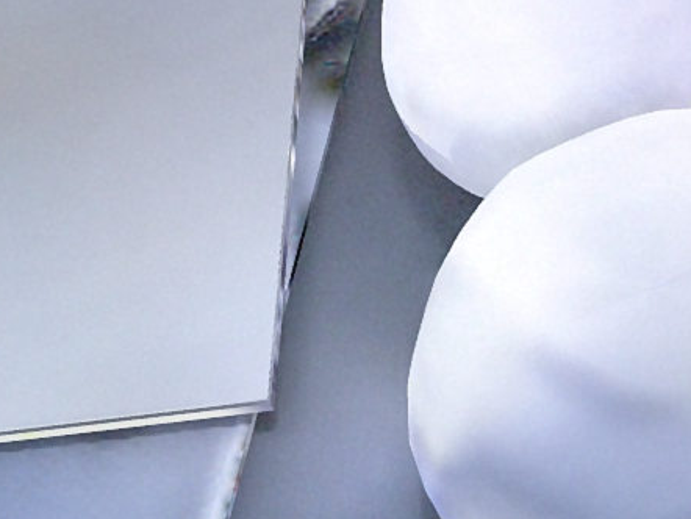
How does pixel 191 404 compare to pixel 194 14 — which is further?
pixel 194 14

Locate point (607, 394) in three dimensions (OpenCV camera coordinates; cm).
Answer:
(4.3, 2.2, 17.3)

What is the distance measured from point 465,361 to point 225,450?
0.07m

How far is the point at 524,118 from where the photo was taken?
0.753 ft

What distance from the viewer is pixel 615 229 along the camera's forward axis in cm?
19.4

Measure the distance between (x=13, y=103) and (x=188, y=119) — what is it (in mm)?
60

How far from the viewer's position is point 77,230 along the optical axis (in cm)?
28.3

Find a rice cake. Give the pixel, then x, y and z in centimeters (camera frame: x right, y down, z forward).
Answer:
(597, 425), at (4.1, 2.7, 17.1)

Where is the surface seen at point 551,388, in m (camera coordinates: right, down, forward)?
(0.035, 0.022, 0.177)

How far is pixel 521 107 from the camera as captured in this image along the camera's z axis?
0.23 metres

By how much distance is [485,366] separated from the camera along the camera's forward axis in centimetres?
18.5

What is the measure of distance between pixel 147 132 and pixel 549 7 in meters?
0.12

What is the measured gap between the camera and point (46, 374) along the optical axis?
255 mm

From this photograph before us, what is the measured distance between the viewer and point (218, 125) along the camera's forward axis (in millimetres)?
294

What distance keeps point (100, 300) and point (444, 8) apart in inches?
4.26

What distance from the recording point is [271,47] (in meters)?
0.31

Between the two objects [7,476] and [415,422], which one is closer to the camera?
[415,422]
